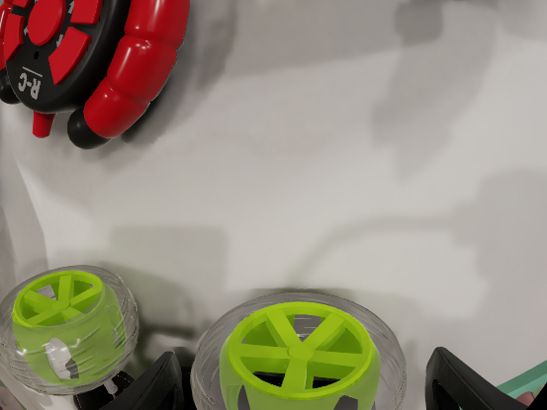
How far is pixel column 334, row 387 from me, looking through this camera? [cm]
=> Looks like 7.0 centimetres.
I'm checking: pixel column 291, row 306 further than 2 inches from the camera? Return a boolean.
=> true
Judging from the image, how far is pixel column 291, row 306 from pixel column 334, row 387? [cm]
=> The distance is about 4.0 centimetres.
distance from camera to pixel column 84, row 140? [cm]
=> Somewhere near 9.5 centimetres.
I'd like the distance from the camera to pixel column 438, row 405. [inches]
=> Looks like 3.4 inches.
